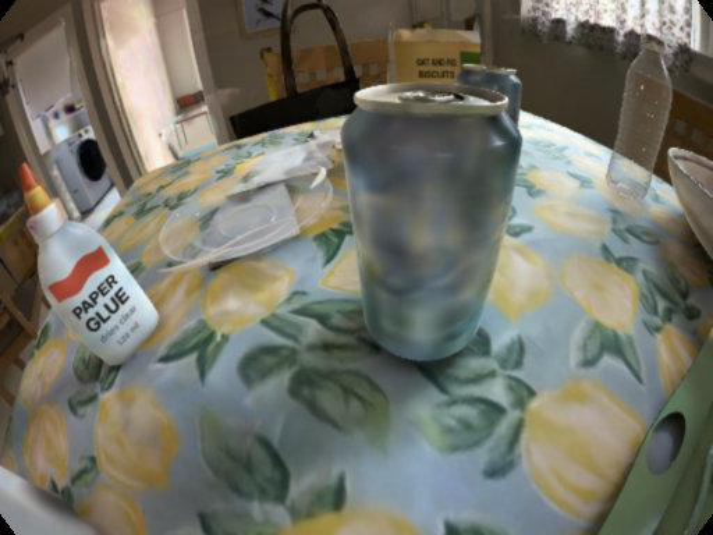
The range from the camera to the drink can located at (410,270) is 103mm.
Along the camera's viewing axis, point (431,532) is 83mm out.
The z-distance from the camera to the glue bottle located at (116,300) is 143mm.
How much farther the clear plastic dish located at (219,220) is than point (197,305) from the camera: 83mm.
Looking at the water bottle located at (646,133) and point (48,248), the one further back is the water bottle located at (646,133).
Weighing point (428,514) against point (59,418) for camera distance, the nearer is point (428,514).
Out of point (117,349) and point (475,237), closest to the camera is point (475,237).
